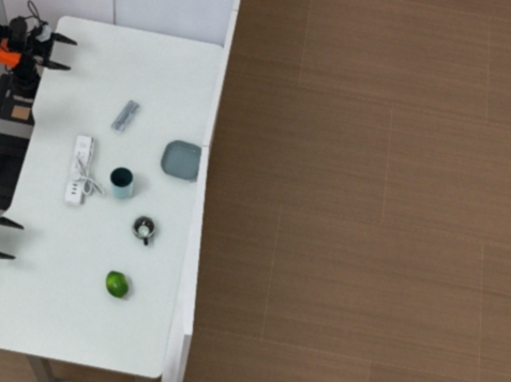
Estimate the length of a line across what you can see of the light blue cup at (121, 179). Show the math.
Real span ≈ 10.3 cm
Opposite edges: (121, 166), (121, 198)
Apparent span = 198 − 166 = 32 px
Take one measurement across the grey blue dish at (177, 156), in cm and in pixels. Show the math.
Real span ≈ 12.6 cm
Opposite edges: (176, 177), (186, 142)
Apparent span = √((186 − 176)² + (177 − 142)²) = 36 px
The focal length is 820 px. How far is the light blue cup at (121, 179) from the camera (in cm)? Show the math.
Distance = focal length × real span / apparent span = 820 × 10.3 / 32 = 263.9 cm
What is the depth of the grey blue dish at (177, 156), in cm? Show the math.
Distance = focal length × real span / apparent span = 820 × 12.6 / 36 = 287.0 cm
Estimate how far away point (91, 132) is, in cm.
272.7
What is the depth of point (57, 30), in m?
2.882
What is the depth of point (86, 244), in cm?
256.2
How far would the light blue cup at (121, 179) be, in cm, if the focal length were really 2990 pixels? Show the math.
Distance = focal length × real span / apparent span = 2990 × 10.3 / 32 = 962.4 cm
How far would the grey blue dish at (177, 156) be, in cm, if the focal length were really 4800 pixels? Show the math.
Distance = focal length × real span / apparent span = 4800 × 12.6 / 36 = 1680.0 cm
